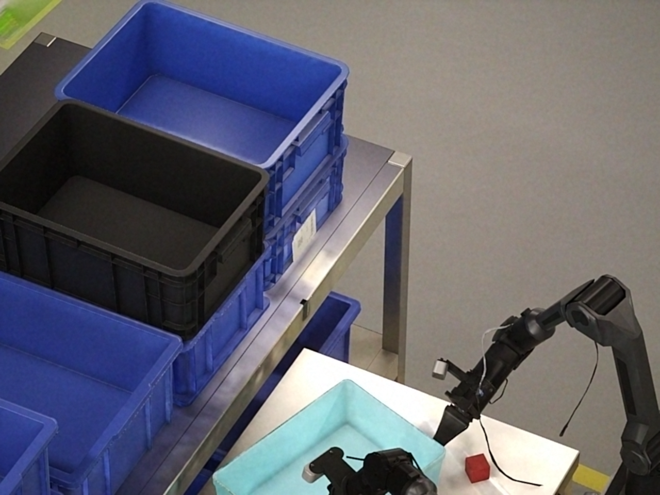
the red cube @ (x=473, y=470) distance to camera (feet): 14.1
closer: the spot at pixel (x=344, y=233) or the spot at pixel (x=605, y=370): spot at pixel (x=344, y=233)
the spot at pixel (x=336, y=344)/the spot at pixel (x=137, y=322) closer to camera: spot at pixel (x=137, y=322)
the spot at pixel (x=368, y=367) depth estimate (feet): 16.7
